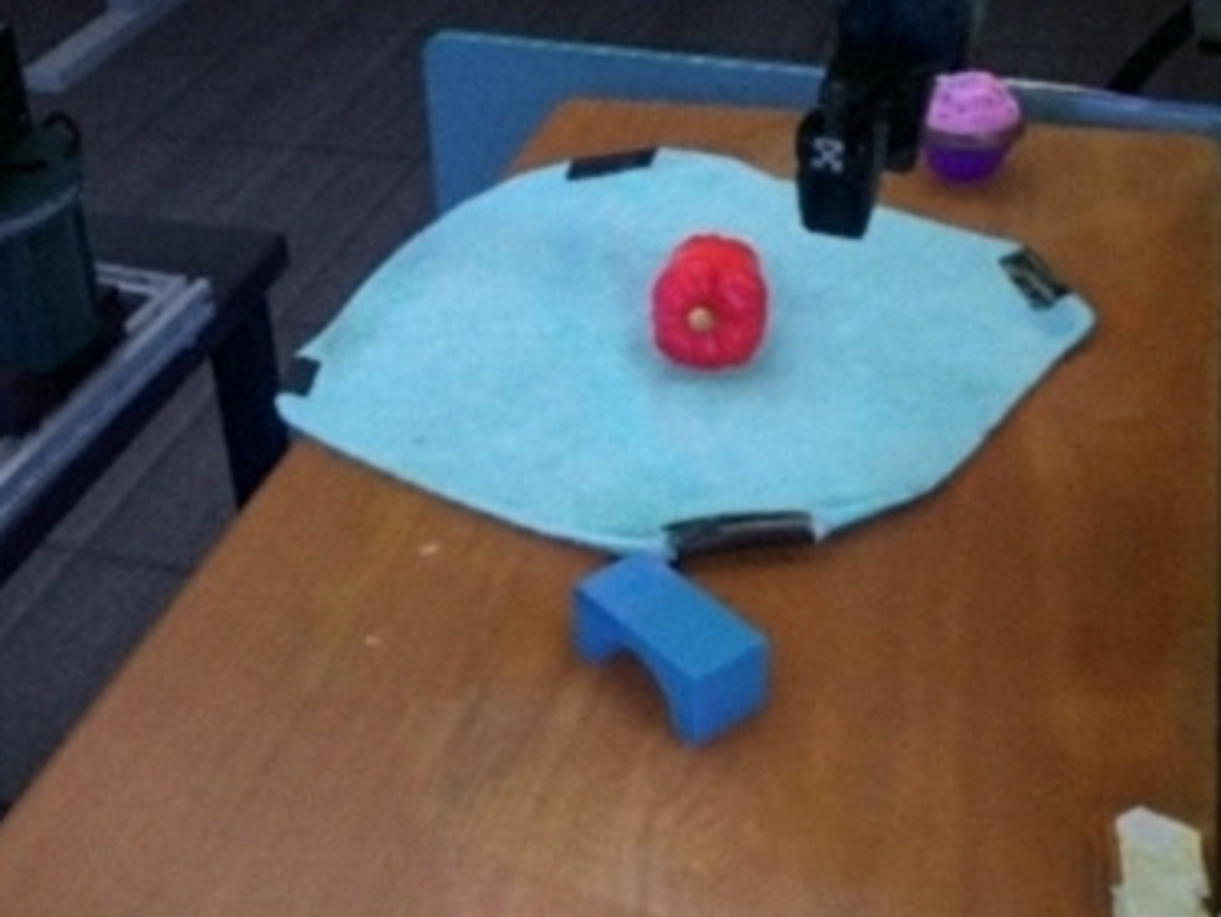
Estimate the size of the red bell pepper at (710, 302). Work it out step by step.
Real size ~ 6.0 cm
Opposite edges: (710, 233), (710, 370)
Size in pixels = 370 - 233 = 137 px
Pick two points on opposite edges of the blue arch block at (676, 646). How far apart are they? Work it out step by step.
Real size ~ 6.6 cm
Opposite edges: (592, 576), (752, 710)
Size in pixels = sqrt((752 - 592)**2 + (710 - 576)**2) = 209 px
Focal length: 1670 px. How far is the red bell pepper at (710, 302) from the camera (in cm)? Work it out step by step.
Depth = focal length * real size / size in pixels = 1670 * 6.0 / 137 = 73.1 cm
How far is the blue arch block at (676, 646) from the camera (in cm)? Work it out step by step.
Depth = focal length * real size / size in pixels = 1670 * 6.6 / 209 = 52.7 cm
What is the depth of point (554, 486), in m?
0.637
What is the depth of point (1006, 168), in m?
0.825
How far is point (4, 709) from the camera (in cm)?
160.5
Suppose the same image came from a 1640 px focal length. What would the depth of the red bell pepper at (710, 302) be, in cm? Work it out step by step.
Depth = focal length * real size / size in pixels = 1640 * 6.0 / 137 = 71.8 cm
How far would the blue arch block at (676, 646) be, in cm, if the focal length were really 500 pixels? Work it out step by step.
Depth = focal length * real size / size in pixels = 500 * 6.6 / 209 = 15.8 cm
